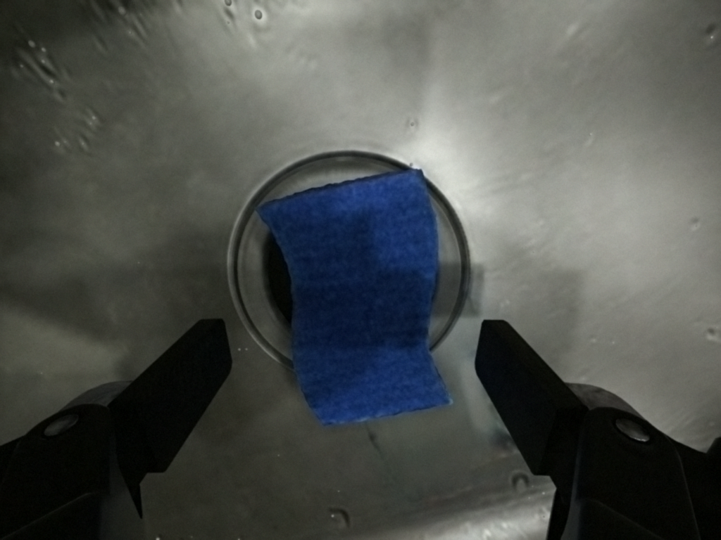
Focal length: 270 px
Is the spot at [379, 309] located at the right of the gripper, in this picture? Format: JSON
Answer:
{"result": true}
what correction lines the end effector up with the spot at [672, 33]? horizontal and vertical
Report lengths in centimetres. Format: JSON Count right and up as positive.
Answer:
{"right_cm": 12.3, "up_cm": 10.7}
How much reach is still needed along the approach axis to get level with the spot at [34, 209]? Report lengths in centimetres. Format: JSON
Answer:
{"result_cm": 2.8}
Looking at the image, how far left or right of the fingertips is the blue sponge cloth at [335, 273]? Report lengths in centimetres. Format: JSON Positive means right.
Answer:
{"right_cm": -0.8}
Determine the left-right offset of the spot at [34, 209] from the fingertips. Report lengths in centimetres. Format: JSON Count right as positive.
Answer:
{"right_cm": -14.3}
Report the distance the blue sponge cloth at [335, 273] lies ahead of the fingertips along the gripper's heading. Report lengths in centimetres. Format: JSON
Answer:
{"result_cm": 1.3}
